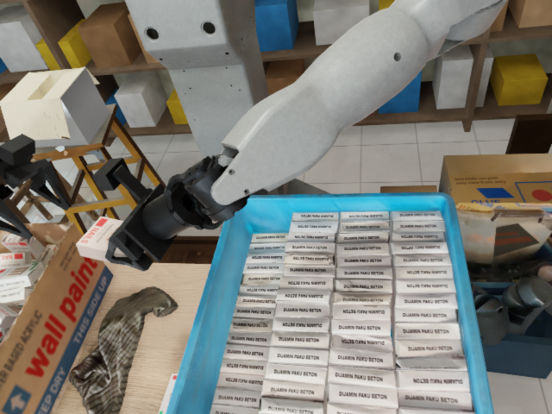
Question: Distance of the checked cloth @ 116,347 from camera < 70 inches?
Answer: yes

Question: depth of the point at 413,374
Answer: 24 inches from the camera.

Question: Find the depth of the carton @ 75,96.
Answer: It's roughly 59 inches from the lens.

Question: Give the range difference of the point at 341,25 relative to the point at 323,107.
Answer: Roughly 65 inches farther from the camera.

